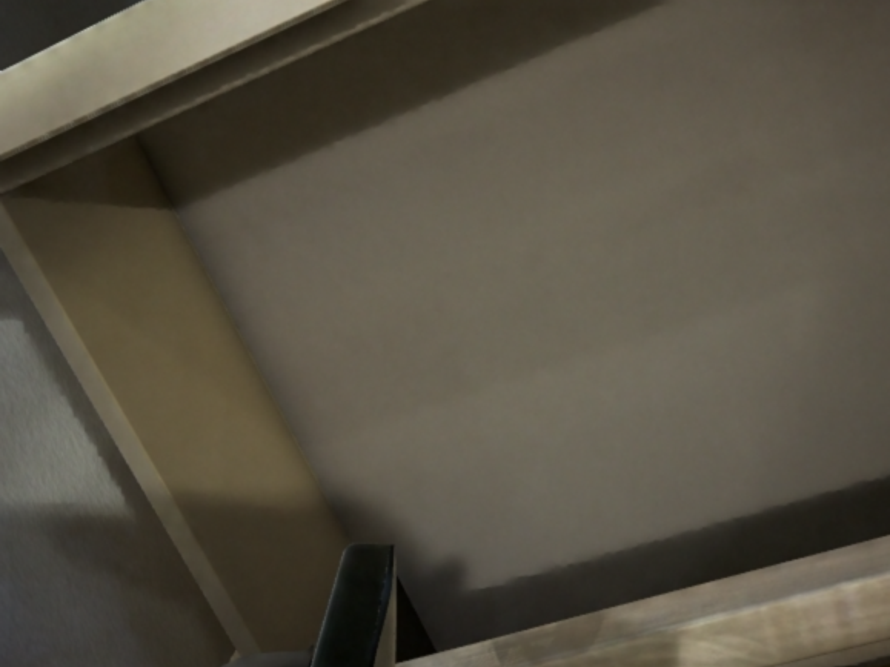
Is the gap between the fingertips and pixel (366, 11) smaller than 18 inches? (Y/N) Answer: Y
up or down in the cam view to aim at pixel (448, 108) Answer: up
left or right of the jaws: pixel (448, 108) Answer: left
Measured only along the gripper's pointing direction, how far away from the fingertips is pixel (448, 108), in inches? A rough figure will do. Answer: 10
